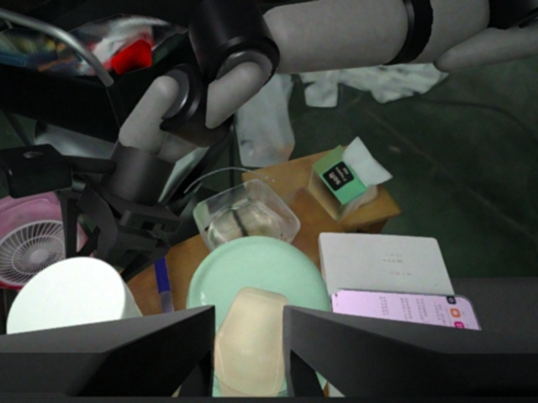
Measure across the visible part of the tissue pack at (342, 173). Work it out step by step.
Actual size: about 11.5 cm
Edge pixels: (326, 155), (363, 197)
Apparent size = sqrt((363 - 326)^2 + (197 - 155)^2) = 56 px
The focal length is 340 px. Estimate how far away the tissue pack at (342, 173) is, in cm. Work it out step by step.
Depth = focal length * actual size / apparent size = 340 * 11.5 / 56 = 69.8 cm
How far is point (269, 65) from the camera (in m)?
0.268
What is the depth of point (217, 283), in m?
0.141
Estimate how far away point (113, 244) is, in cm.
27.4
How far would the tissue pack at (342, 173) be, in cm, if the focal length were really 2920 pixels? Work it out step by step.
Depth = focal length * actual size / apparent size = 2920 * 11.5 / 56 = 599.6 cm
